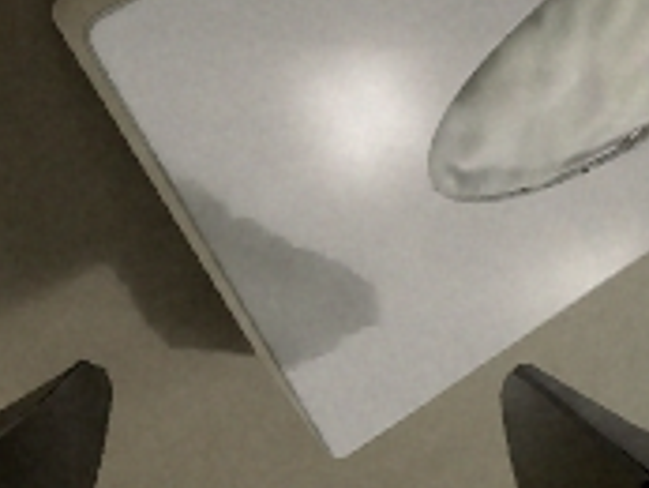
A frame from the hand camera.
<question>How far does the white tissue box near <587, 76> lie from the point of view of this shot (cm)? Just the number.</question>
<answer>17.0</answer>
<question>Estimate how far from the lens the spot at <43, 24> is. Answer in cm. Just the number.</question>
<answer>17.2</answer>
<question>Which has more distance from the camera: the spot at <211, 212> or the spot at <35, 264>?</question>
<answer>spot at <35, 264></answer>
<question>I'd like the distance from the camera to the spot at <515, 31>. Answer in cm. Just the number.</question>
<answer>16.0</answer>
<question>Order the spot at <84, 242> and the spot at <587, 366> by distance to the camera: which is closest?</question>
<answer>spot at <84, 242></answer>
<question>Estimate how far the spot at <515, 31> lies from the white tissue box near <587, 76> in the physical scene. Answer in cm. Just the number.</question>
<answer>2.4</answer>
